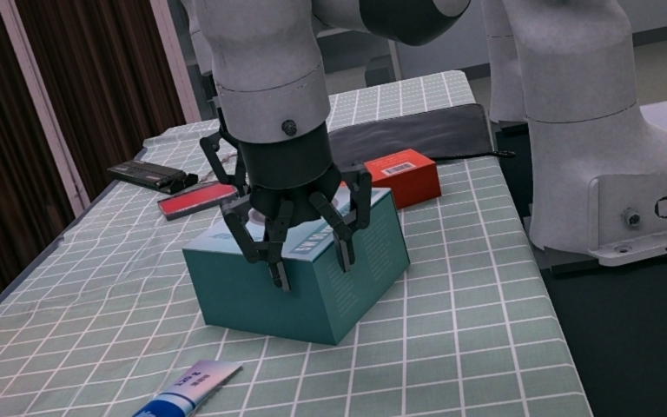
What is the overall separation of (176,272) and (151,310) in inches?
3.83

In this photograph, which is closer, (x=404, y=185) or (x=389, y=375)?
(x=389, y=375)

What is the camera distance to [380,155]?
1.251 m

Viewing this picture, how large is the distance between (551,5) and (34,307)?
28.26 inches

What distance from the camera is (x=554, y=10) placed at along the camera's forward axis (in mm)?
770

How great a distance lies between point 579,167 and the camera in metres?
0.783

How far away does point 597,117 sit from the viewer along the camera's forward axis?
766mm

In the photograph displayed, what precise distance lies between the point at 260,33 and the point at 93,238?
746 mm

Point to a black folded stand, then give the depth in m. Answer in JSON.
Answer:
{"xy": [166, 185], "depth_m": 1.385}

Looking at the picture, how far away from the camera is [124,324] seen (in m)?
0.911

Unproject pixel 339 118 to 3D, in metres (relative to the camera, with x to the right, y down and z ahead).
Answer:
(0.011, -0.180, 1.581)

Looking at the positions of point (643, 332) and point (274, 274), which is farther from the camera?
point (643, 332)

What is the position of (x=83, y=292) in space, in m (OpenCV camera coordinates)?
(-0.325, 0.109, 1.030)

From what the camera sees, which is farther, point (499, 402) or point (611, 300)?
point (611, 300)

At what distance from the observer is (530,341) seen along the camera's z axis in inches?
27.23

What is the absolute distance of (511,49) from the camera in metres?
1.244

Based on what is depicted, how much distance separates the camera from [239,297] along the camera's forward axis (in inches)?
31.68

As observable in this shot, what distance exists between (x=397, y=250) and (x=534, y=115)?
20.2 cm
